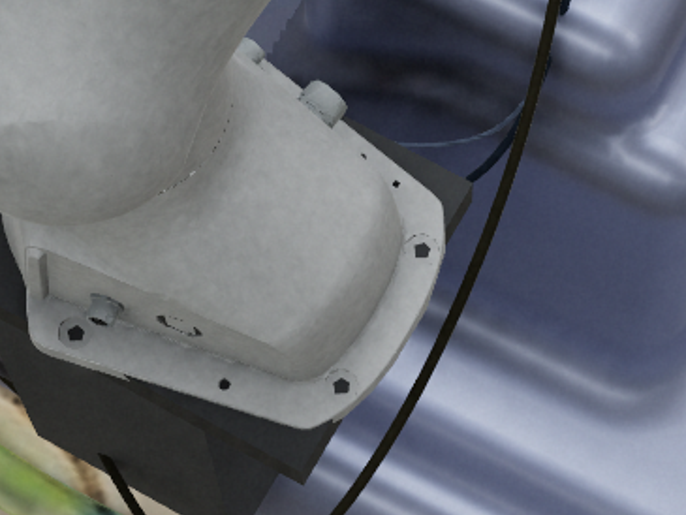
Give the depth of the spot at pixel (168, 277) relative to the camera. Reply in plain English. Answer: The spot at pixel (168, 277) lies at roughly 1.4m from the camera.
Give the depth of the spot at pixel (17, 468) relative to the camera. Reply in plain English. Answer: The spot at pixel (17, 468) lies at roughly 1.9m from the camera.
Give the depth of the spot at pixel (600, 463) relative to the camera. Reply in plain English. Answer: The spot at pixel (600, 463) lies at roughly 1.8m from the camera.
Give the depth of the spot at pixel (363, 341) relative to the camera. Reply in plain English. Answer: The spot at pixel (363, 341) lies at roughly 1.5m from the camera.
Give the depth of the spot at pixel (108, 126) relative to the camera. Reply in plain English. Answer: The spot at pixel (108, 126) lies at roughly 1.1m from the camera.
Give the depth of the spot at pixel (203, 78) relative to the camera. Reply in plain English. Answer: The spot at pixel (203, 78) lies at roughly 1.1m from the camera.
